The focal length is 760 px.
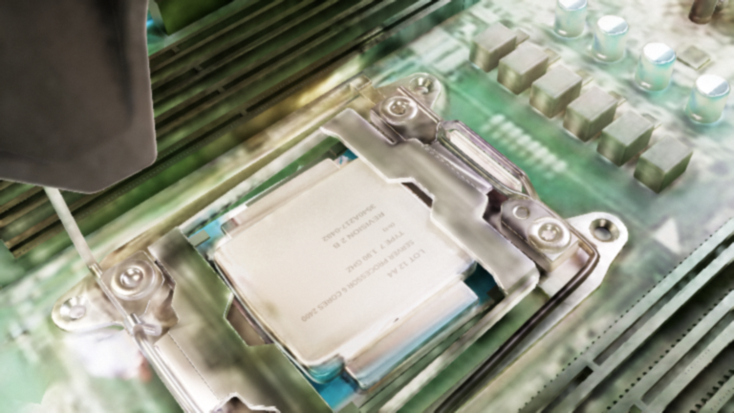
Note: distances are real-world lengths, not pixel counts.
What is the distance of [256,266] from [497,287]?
48 millimetres

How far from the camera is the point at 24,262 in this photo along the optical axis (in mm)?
160

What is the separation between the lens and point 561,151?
0.176 meters

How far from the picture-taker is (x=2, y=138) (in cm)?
9.7

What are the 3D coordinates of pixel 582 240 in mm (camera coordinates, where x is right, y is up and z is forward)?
(43, -7, 154)

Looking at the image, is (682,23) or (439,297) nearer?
(439,297)

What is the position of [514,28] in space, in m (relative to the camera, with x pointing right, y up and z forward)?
(0.039, 0.047, 0.203)

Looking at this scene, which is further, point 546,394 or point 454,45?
point 454,45

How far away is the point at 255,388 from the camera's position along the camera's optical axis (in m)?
0.137

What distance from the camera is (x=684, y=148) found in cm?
16.5

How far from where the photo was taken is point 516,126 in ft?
0.595

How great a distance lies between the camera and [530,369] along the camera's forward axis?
0.143m

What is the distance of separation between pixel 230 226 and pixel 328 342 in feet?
0.117

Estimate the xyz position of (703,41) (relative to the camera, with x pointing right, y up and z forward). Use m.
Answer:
(0.087, 0.042, 0.196)

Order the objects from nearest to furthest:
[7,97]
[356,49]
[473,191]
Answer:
[7,97] → [473,191] → [356,49]

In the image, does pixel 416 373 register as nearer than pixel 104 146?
No

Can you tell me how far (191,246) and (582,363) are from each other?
8.0 centimetres

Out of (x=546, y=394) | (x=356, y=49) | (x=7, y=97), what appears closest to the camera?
(x=7, y=97)

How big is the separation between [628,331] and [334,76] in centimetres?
9.1

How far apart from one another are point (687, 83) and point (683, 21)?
0.024m

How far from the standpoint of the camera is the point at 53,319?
0.502 feet

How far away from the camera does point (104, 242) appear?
0.166 metres

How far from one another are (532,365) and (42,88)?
0.320 ft
